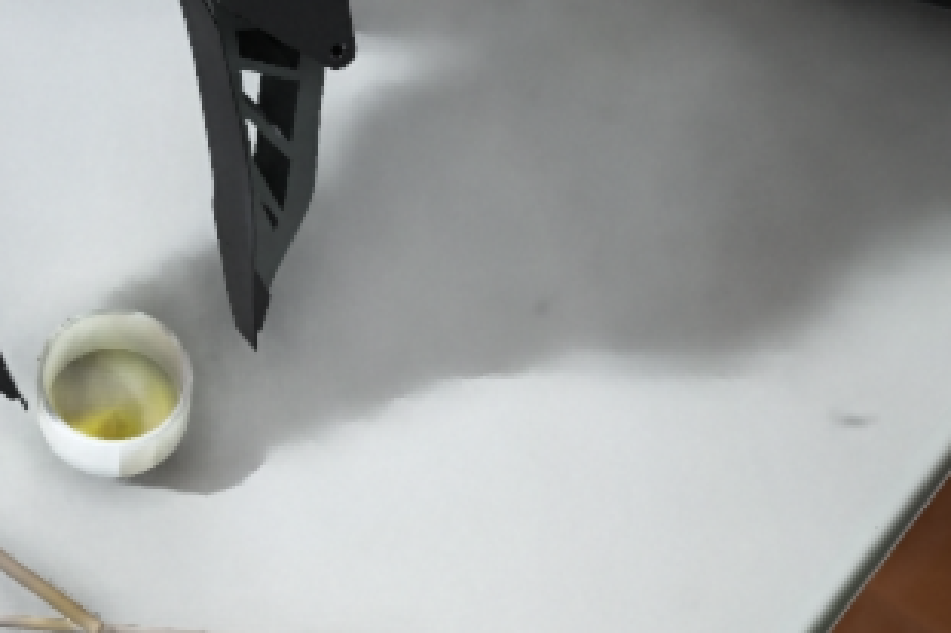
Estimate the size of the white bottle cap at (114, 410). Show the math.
Real size ≈ 3.4 cm
Edges: (114, 308), (114, 477)
Size in the image = 477 - 308 = 169 px
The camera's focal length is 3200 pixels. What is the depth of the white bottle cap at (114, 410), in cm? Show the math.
Depth = focal length · real size / size in the image = 3200 · 3.4 / 169 = 64.4 cm
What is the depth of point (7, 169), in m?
0.68
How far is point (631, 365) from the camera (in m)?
0.68
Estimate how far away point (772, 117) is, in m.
0.71
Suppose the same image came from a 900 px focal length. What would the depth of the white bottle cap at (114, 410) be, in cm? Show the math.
Depth = focal length · real size / size in the image = 900 · 3.4 / 169 = 18.1 cm
